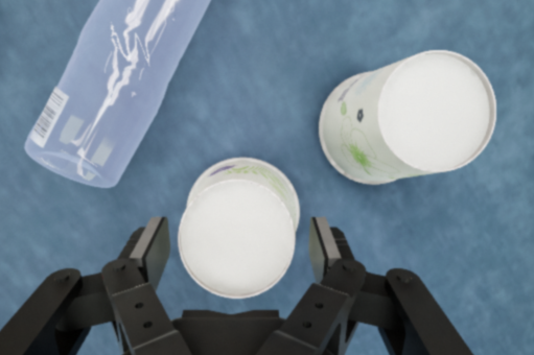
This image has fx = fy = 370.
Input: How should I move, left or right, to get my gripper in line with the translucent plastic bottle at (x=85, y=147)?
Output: left
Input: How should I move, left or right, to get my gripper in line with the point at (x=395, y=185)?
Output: right
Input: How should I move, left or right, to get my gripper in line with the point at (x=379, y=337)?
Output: right
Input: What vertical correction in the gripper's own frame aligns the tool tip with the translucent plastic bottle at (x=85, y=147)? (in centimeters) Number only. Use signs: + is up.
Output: 4
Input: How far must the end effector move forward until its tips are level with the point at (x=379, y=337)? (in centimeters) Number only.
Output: 3
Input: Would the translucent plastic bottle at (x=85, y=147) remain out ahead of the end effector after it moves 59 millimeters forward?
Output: No.
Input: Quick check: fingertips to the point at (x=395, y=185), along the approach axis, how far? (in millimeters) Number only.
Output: 68
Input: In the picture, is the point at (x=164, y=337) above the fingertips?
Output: No.
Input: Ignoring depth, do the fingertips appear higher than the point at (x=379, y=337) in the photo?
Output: Yes.
